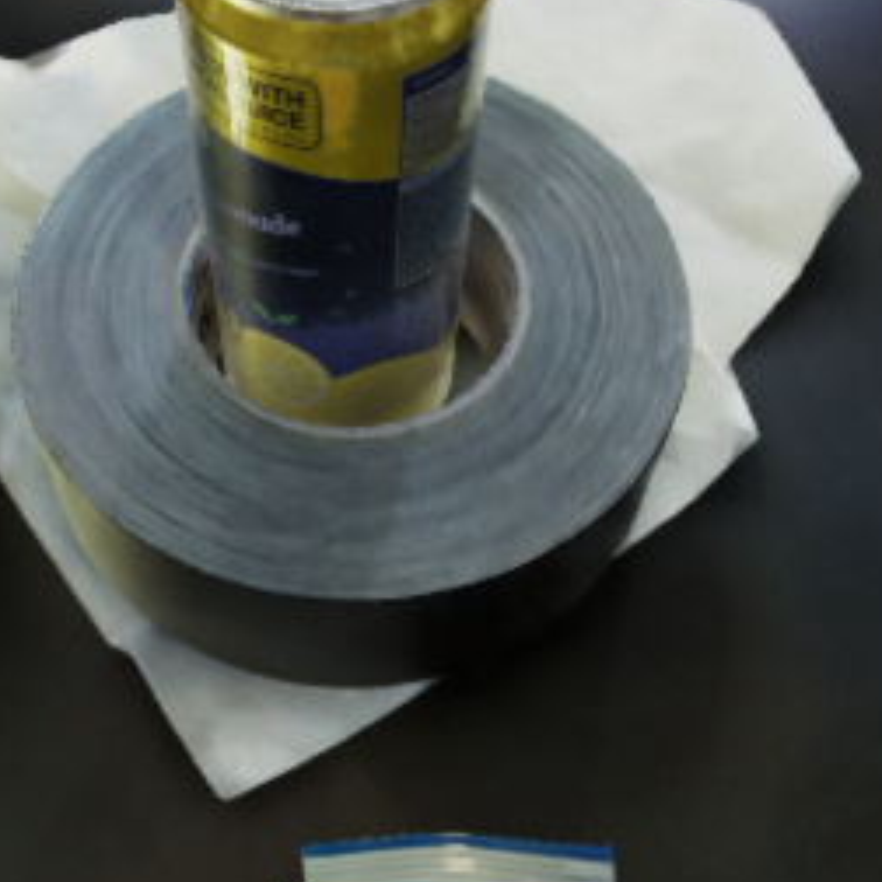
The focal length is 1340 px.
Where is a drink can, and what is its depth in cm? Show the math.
Pixel: (316, 141)
Edge pixels: (192, 117), (478, 117)
Apparent size = 478 − 192 = 286 px
Actual size ≈ 5.3 cm
Depth = focal length × actual size ÷ apparent size = 1340 × 5.3 ÷ 286 = 24.8 cm
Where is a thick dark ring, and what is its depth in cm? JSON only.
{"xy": [131, 386], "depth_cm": 29.0}
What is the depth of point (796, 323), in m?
0.36
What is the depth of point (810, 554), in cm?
32.4
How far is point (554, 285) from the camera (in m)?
0.31
